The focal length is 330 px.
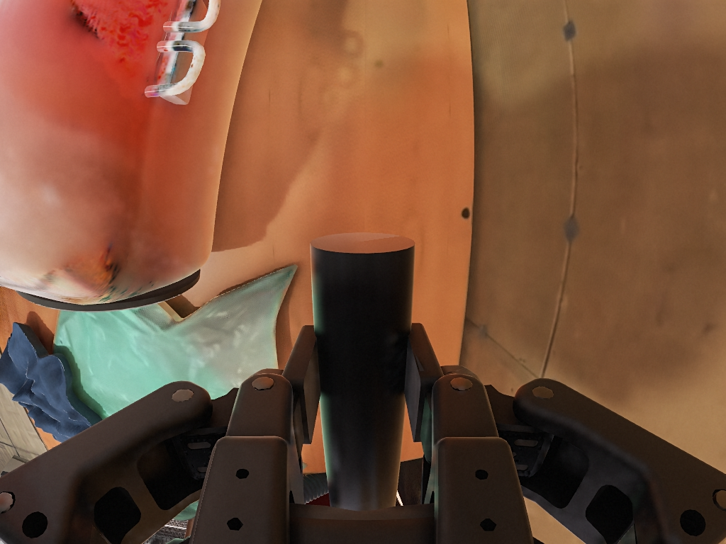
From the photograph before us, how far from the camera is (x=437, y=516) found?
1.35 inches

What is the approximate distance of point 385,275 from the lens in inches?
3.39

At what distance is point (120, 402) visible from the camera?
264 millimetres

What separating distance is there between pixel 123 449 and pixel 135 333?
0.24 meters

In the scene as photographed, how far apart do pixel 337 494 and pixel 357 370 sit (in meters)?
0.07

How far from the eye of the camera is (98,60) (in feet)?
0.22

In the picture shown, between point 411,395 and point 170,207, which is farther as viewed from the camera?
point 170,207

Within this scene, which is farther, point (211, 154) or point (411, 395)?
point (211, 154)

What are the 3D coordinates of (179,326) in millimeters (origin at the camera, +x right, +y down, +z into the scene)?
(-154, 46, 246)

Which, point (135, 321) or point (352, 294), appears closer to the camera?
point (352, 294)

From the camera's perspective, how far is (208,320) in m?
0.25

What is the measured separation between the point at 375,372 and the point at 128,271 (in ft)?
0.37

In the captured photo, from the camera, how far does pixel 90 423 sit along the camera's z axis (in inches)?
9.34

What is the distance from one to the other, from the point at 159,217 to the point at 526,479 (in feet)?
0.55

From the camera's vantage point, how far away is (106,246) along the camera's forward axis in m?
0.10

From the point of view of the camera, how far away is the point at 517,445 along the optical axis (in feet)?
0.20

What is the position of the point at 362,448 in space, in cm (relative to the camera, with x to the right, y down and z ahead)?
(0.0, 6.0, 10.3)
